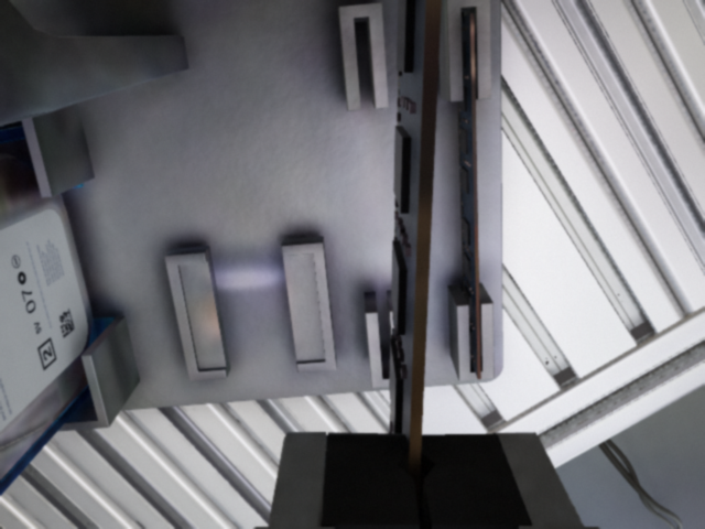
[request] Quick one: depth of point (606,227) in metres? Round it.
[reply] Approximately 0.25 m.
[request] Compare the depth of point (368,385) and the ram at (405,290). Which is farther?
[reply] Point (368,385).
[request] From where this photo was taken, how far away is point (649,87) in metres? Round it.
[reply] Approximately 0.23 m.
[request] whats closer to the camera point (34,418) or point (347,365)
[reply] Point (34,418).
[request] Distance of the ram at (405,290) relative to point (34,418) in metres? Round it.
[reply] Approximately 0.18 m.
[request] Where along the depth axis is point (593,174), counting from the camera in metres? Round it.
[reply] Approximately 0.24 m.
